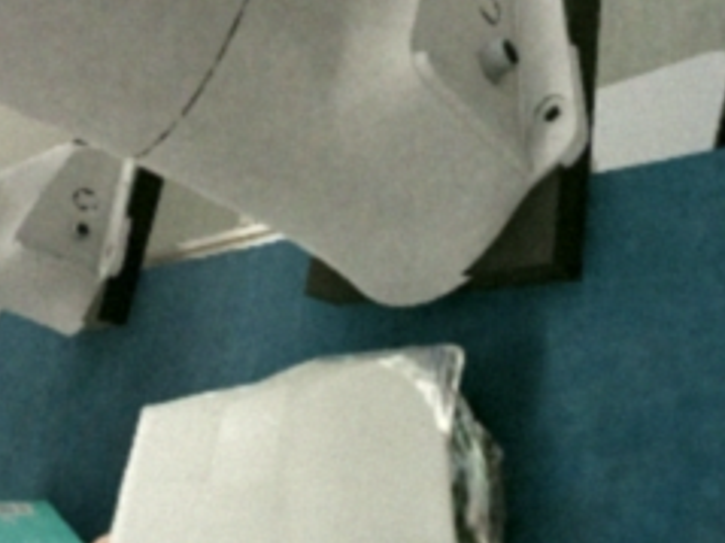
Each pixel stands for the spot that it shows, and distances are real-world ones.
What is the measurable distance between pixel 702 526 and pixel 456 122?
0.170 meters

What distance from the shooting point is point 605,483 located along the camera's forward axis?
0.696 feet

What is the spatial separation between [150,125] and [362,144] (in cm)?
7.1

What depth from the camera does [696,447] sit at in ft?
0.629

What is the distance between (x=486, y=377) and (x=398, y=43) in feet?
0.497

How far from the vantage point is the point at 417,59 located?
0.210 metres

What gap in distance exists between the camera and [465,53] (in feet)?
0.784

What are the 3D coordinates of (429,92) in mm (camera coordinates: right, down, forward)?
(26, -65, 214)

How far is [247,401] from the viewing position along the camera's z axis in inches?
10.39

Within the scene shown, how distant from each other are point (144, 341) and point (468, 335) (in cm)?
39.1

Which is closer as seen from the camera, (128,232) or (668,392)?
(668,392)

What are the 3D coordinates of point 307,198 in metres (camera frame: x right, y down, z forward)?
(-0.019, -0.028, 0.233)

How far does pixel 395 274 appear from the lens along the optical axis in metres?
0.273

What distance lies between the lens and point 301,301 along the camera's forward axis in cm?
40.4

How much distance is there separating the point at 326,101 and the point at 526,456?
16.6 centimetres

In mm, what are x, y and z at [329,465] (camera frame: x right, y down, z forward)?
(-11, 70, 209)

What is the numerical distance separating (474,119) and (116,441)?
1.556 ft

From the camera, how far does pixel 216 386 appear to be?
453 millimetres

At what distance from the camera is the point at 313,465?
21.1cm
